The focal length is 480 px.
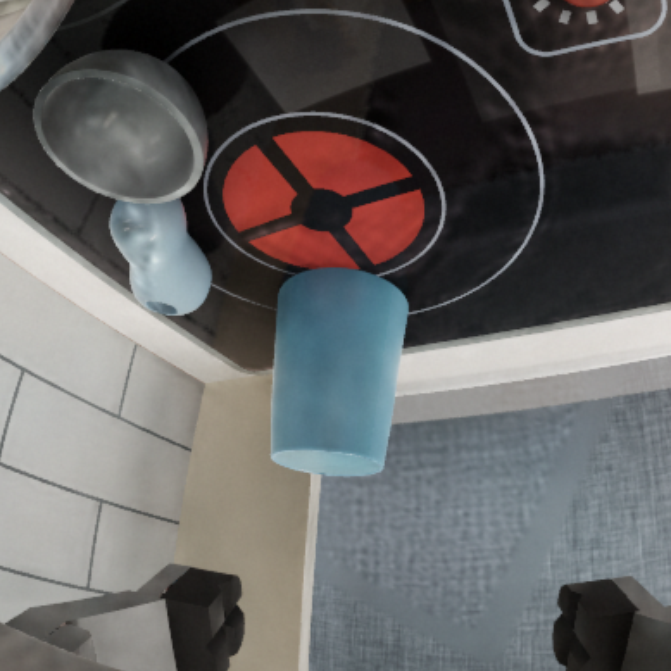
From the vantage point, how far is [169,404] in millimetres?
224

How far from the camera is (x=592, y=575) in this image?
0.212 metres

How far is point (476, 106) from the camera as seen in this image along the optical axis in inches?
3.31

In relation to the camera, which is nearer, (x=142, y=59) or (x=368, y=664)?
(x=142, y=59)

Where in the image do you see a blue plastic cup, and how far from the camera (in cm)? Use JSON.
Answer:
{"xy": [332, 325], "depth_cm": 13.1}

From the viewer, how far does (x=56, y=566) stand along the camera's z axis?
15.2 centimetres

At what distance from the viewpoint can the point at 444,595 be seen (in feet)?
0.820

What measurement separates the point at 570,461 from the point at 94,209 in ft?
0.860

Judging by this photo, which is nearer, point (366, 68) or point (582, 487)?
point (366, 68)

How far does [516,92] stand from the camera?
79mm

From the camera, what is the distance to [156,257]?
4.19 inches

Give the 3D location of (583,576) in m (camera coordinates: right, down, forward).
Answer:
(0.130, 0.134, 0.214)

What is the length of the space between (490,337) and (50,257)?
0.163 m

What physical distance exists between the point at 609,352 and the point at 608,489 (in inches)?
4.07

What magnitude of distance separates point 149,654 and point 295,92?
0.353 ft

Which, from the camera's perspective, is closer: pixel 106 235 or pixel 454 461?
pixel 106 235

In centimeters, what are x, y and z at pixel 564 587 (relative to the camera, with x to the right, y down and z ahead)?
(4.2, 4.9, 7.6)

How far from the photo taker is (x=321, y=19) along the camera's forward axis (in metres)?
0.072
